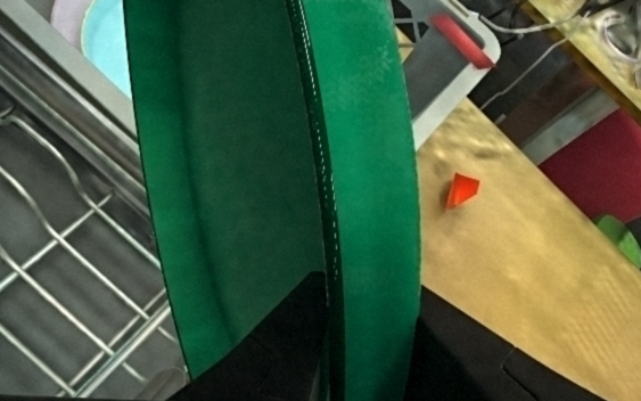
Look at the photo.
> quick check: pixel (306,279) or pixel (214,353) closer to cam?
Pixel (306,279)
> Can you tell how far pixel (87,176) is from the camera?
Approximately 0.383 meters
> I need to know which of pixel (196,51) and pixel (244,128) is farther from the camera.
Pixel (196,51)
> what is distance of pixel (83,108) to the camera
Approximately 0.313 meters
